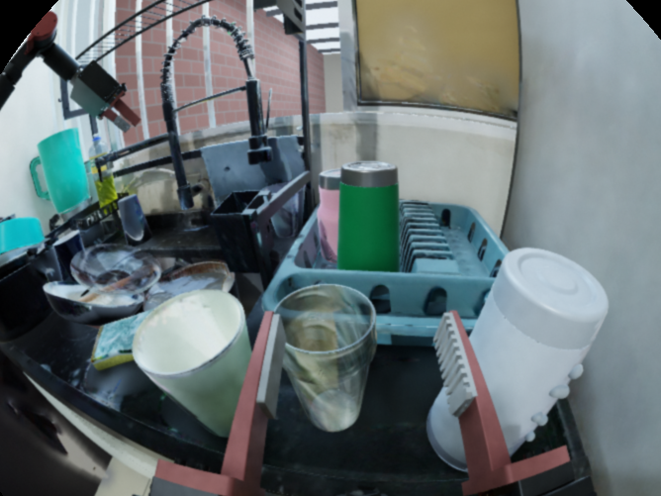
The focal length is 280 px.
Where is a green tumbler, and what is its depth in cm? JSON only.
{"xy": [372, 185], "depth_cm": 29.5}
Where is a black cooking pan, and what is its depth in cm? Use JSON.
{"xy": [31, 315], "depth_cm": 27.0}
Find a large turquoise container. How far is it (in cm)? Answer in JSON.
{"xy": [58, 168], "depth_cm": 43.0}
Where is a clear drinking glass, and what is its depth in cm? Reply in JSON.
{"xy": [333, 316], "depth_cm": 21.5}
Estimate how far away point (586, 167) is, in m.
0.244
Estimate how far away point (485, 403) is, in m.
0.082
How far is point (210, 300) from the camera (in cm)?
21.6
